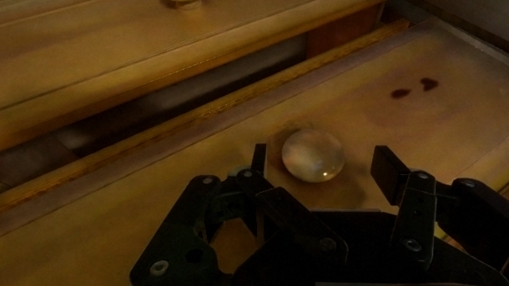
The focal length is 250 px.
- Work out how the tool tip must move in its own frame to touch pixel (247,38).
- Measured from the fingertips in the gripper frame, pixel (247,38) lies 2.3 in left, 2.7 in up and 4.7 in forward.
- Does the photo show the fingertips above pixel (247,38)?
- No.
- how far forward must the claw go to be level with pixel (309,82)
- The approach depth from the fingertips to pixel (309,82) is about 4.0 in.
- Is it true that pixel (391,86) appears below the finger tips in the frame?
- No.
